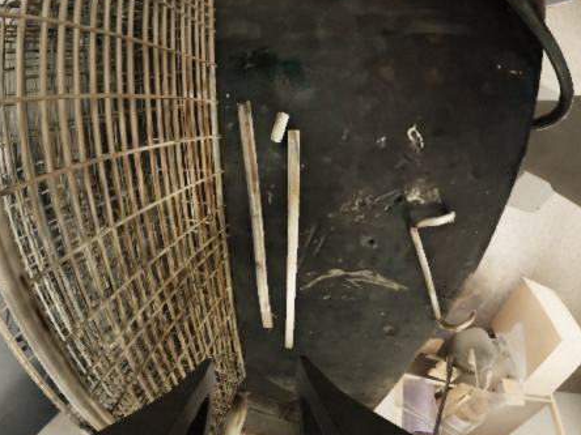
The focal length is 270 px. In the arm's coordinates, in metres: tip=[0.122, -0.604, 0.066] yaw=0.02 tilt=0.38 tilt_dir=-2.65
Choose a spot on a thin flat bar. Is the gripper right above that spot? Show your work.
Thin flat bar: pixel (293, 149)
Spot straight below the gripper: (307, 255)
Gap right in the image ≈ -0.015 m
Gap up in the image ≈ 0.073 m
Image right, in the arm's axes = (cos(yaw), sin(yaw)) = (cos(0.02), sin(0.02)) = (1.000, 0.020)
Image up, in the arm's axes = (-sin(yaw), cos(yaw)) = (-0.020, 1.000)
Move = gap right × image right + gap up × image up = -0.015 × (1.000, 0.020) + 0.073 × (-0.020, 1.000) = (-0.016, 0.073) m
New position = tip + move = (0.122, -0.604) + (-0.016, 0.073) = (0.106, -0.531) m
Distance to move = √((-0.016)² + 0.073²) = 0.075 m
Lined up (within 0.02 m)? 0.075 ≥ 0.02, so no
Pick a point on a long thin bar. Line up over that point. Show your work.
Long thin bar: pixel (253, 195)
Spot straight below the gripper: (307, 255)
Gap right in the image ≈ -0.040 m
Gap up in the image ≈ 0.040 m
Image right, in the arm's axes = (cos(yaw), sin(yaw)) = (cos(0.02), sin(0.02)) = (1.000, 0.020)
Image up, in the arm's axes = (-sin(yaw), cos(yaw)) = (-0.020, 1.000)
Move = gap right × image right + gap up × image up = -0.040 × (1.000, 0.020) + 0.040 × (-0.020, 1.000) = (-0.041, 0.039) m
New position = tip + move = (0.122, -0.604) + (-0.041, 0.039) = (0.081, -0.565) m
Distance to move = √((-0.041)² + 0.039²) = 0.057 m
Already lined up (within 0.02 m)? 0.057 ≥ 0.02, so no
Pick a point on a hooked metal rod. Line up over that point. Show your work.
Hooked metal rod: pixel (412, 230)
Spot straight below the gripper: (307, 255)
Gap right in the image ≈ 0.064 m
Gap up in the image ≈ 0.036 m
Image right, in the arm's axes = (cos(yaw), sin(yaw)) = (cos(0.02), sin(0.02)) = (1.000, 0.020)
Image up, in the arm's axes = (-sin(yaw), cos(yaw)) = (-0.020, 1.000)
Move = gap right × image right + gap up × image up = 0.064 × (1.000, 0.020) + 0.036 × (-0.020, 1.000) = (0.063, 0.037) m
New position = tip + move = (0.122, -0.604) + (0.063, 0.037) = (0.185, -0.567) m
Distance to move = √(0.063² + 0.037²) = 0.073 m
Already lined up (within 0.02 m)? 0.073 ≥ 0.02, so no
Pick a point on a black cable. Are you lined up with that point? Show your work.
Black cable: pixel (541, 123)
Spot straight below the gripper: (307, 255)
Gap right in the image ≈ 0.173 m
Gap up in the image ≈ 0.128 m
Image right, in the arm's axes = (cos(yaw), sin(yaw)) = (cos(0.02), sin(0.02)) = (1.000, 0.020)
Image up, in the arm's axes = (-sin(yaw), cos(yaw)) = (-0.020, 1.000)
Move = gap right × image right + gap up × image up = 0.173 × (1.000, 0.020) + 0.128 × (-0.020, 1.000) = (0.170, 0.131) m
New position = tip + move = (0.122, -0.604) + (0.170, 0.131) = (0.292, -0.473) m
Distance to move = √(0.170² + 0.131²) = 0.215 m
Lined up (within 0.02 m)? 0.215 ≥ 0.02, so no
